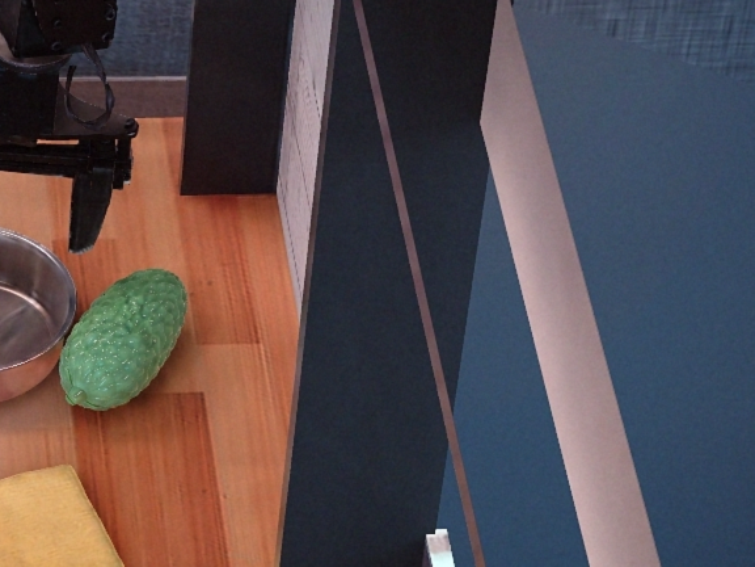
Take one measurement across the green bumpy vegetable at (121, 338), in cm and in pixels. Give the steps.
True size ≈ 4.2 cm
Endpoints: (83, 313), (162, 365)
Size in the image = √((162 - 83)² + (365 - 313)²) = 95 px
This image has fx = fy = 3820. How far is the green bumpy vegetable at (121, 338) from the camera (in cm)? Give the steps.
Depth = focal length · true size / size in the image = 3820 · 4.2 / 95 = 168.9 cm
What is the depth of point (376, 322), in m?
1.409
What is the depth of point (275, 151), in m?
1.788
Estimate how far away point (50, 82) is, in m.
1.628
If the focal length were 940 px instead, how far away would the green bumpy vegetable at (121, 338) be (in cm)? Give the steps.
Depth = focal length · true size / size in the image = 940 · 4.2 / 95 = 41.6 cm
